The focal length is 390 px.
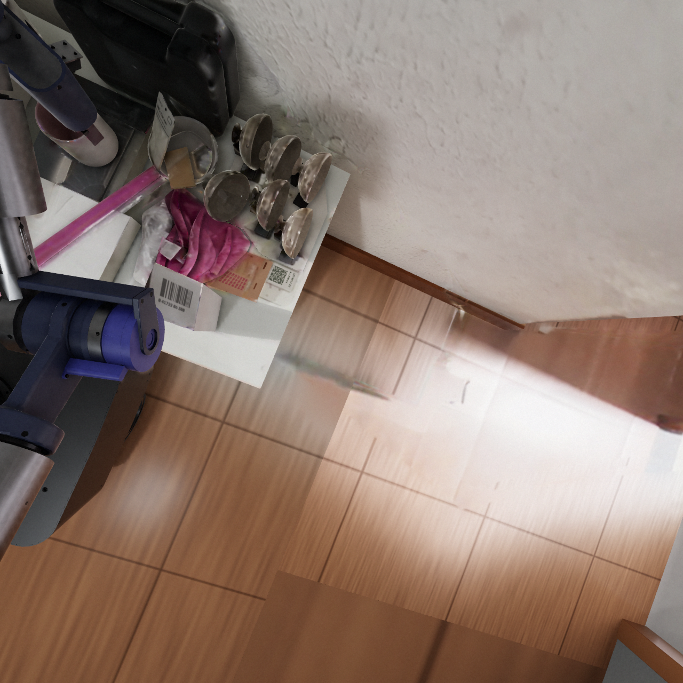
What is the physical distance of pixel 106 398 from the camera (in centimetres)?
99.8

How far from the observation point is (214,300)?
2.276 feet

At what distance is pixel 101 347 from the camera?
0.393 meters

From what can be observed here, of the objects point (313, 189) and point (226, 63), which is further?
point (313, 189)

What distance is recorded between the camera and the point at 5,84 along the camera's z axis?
0.324 m

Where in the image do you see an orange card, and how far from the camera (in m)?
(249, 276), 0.789 m

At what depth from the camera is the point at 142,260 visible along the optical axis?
28.90 inches

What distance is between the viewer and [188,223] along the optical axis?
0.741 meters

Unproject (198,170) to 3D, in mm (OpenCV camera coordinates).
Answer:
(-266, -318, 720)

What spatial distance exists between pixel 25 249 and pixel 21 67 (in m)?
0.192

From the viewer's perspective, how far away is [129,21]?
0.579 meters

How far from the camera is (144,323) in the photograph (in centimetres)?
40.7

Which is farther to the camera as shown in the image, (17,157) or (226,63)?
(226,63)

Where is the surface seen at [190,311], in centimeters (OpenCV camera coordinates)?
(-22.1, -4.4, 56.7)

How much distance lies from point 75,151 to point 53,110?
0.221m

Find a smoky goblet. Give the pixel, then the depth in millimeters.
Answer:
(254, 130), 680 millimeters

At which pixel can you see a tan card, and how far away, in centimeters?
(180, 158), 70.7 centimeters

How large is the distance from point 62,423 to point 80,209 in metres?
0.586

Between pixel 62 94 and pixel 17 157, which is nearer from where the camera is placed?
pixel 17 157

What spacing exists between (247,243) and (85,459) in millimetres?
716
